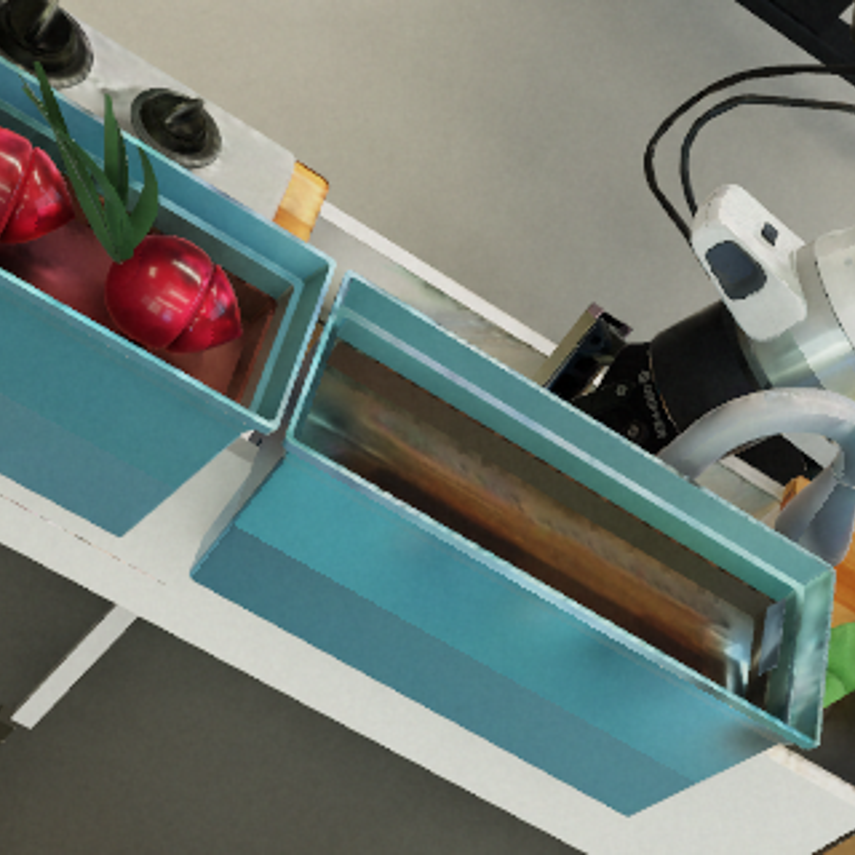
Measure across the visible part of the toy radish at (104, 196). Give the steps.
Real size ≈ 11.5 cm
Opposite edges: (42, 101), (204, 349)
Size in the image = √((204 - 42)² + (349 - 101)²) = 296 px
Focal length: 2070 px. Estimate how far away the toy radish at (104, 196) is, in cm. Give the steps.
Distance = focal length · real size / size in the image = 2070 · 11.5 / 296 = 80.4 cm
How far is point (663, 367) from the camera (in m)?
1.05
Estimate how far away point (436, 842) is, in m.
1.05
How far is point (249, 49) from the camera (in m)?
2.02
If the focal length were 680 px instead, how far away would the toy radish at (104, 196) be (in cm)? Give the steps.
Distance = focal length · real size / size in the image = 680 · 11.5 / 296 = 26.4 cm
